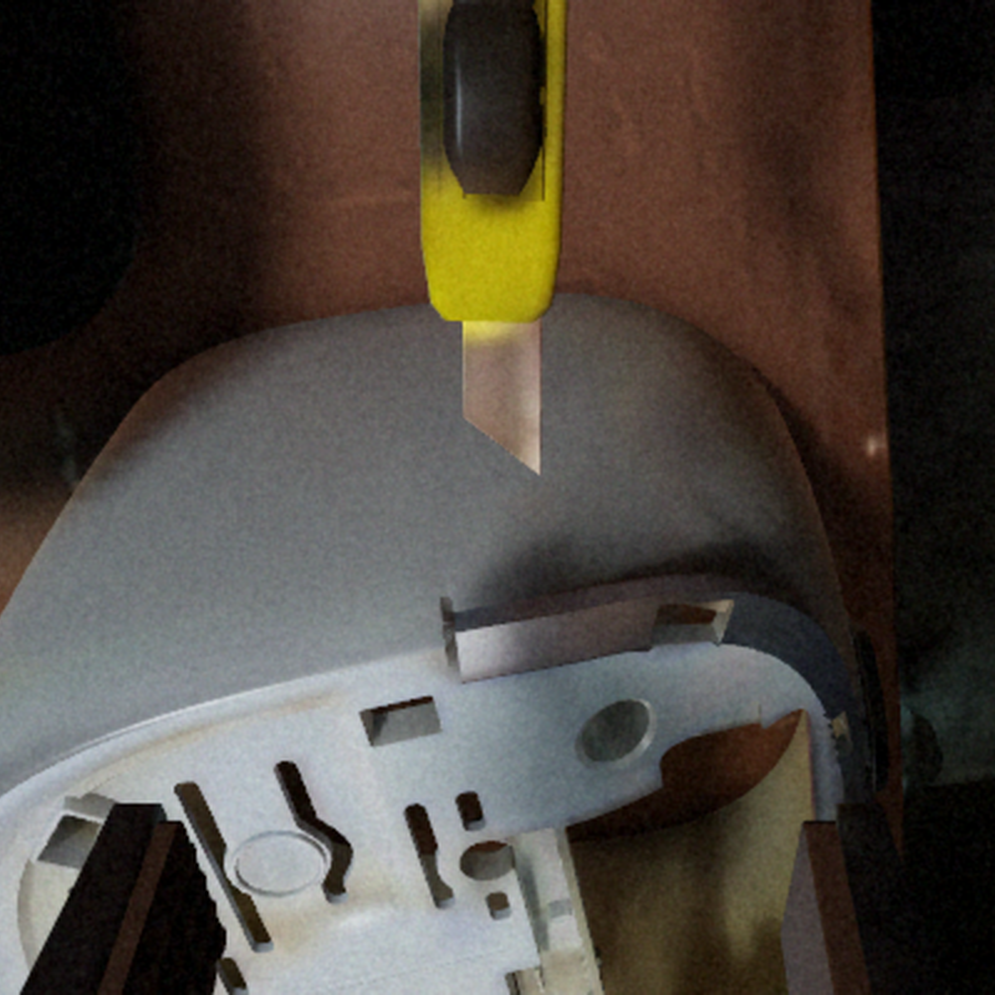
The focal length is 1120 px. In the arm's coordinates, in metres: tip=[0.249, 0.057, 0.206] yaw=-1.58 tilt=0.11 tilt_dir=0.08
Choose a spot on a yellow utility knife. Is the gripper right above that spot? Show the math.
Yellow utility knife: pixel (478, 85)
Where the gripper would land: (560, 215)
Error right in the picture ≈ -0.004 m
Error up in the picture ≈ 0.065 m
Picture right, in the arm's axes = (cos(yaw), sin(yaw)) = (cos(-1.58), sin(-1.58)) = (-0.009, -1.000)
Picture up, in the arm's axes = (-sin(yaw), cos(yaw)) = (1.000, -0.009)
Move = error right * picture right + error up * picture up = -0.004 * (-0.009, -1.000) + 0.065 * (1.000, -0.009) = (0.065, 0.003) m
Goal = tip + move = (0.249, 0.057) + (0.065, 0.003) = (0.314, 0.060) m
Distance to move = sqrt(0.065^2 + 0.003^2) = 0.065 m
Lined up (within 0.02 m)? 0.065 >= 0.02, so no
